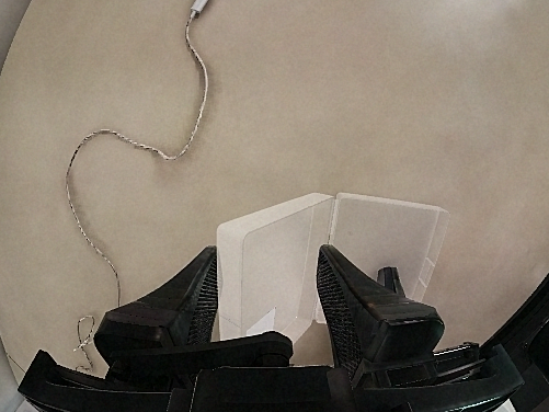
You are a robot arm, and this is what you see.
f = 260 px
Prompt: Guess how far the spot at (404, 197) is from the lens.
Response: 0.178 m

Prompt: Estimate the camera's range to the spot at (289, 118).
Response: 0.171 m

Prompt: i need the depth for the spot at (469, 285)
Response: 0.193 m

